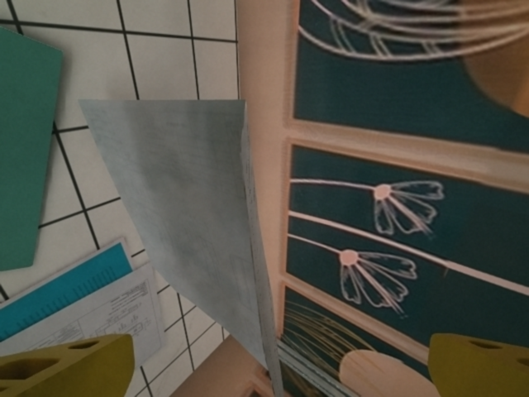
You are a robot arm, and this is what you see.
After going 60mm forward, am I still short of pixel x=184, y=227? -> Yes.
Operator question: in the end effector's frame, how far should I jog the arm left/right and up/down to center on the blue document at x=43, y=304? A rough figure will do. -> Left 28cm; down 13cm.
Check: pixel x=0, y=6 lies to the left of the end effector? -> Yes.
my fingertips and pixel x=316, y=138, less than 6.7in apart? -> No.
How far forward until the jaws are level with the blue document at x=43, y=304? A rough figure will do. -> 23cm.
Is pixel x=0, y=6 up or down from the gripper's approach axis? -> Up.
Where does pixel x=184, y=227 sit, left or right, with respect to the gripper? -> Left.
